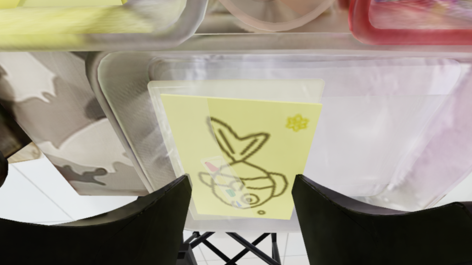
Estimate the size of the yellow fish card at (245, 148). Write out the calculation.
Physical span ≈ 9.0 cm
Edge pixels: (166, 149), (310, 148)
Apparent span = √((310 − 166)² + (149 − 148)²) = 144 px
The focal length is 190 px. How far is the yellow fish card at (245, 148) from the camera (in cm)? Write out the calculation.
Depth = focal length × physical span ÷ apparent span = 190 × 9.0 ÷ 144 = 11.9 cm
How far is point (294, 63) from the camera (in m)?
0.14
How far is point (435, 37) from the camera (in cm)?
8.8
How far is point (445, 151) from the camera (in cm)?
15.8
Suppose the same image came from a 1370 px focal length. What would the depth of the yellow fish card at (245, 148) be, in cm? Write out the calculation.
Depth = focal length × physical span ÷ apparent span = 1370 × 9.0 ÷ 144 = 85.6 cm
